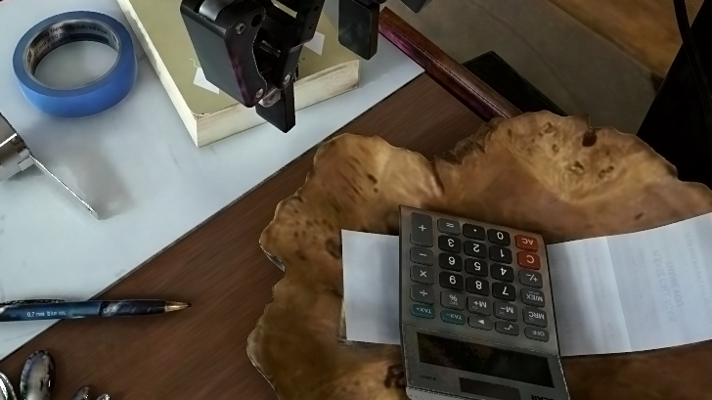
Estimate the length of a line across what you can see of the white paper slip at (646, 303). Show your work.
Actual size ≈ 7.7 cm
Endpoints: (632, 232), (655, 348)
Apparent size = √((655 - 632)² + (348 - 232)²) = 118 px
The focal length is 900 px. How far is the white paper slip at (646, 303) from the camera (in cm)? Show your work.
Depth = focal length · actual size / apparent size = 900 · 7.7 / 118 = 58.7 cm
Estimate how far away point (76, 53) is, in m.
0.747
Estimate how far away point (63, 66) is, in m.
0.739
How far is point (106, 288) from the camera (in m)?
0.616
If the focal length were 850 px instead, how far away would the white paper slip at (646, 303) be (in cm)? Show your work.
Depth = focal length · actual size / apparent size = 850 · 7.7 / 118 = 55.5 cm
